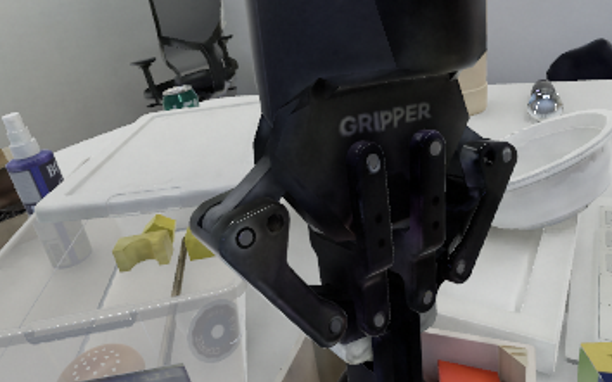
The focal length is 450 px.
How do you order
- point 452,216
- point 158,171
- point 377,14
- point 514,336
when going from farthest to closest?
1. point 158,171
2. point 514,336
3. point 452,216
4. point 377,14

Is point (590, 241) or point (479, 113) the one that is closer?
point (590, 241)

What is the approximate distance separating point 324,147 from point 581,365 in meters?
0.244

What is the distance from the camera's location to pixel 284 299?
5.36 inches

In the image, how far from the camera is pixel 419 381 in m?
0.183

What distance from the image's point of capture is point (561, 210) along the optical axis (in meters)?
0.396

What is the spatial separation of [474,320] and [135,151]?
375 mm

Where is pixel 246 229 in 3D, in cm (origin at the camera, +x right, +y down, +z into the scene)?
(-1.7, 1.0, 12.4)

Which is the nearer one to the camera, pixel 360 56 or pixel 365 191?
pixel 360 56

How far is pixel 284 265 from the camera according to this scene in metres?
0.134

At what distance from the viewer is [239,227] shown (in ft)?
0.404

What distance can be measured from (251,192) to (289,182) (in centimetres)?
1.2

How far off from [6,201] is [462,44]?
766mm

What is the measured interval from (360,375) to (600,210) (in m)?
0.402

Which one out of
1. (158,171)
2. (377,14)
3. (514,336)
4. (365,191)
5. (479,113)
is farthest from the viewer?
(479,113)

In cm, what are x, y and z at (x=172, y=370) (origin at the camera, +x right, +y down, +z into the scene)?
(-8.8, 11.7, 29.4)

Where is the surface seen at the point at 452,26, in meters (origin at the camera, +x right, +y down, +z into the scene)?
(0.038, -0.043, 0.121)

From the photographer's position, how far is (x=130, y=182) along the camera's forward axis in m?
0.404

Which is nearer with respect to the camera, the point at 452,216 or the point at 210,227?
the point at 210,227

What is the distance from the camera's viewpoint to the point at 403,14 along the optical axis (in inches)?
4.50

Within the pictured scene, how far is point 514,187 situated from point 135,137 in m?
0.422

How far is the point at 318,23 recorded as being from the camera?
0.117m

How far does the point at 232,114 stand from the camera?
0.597 meters
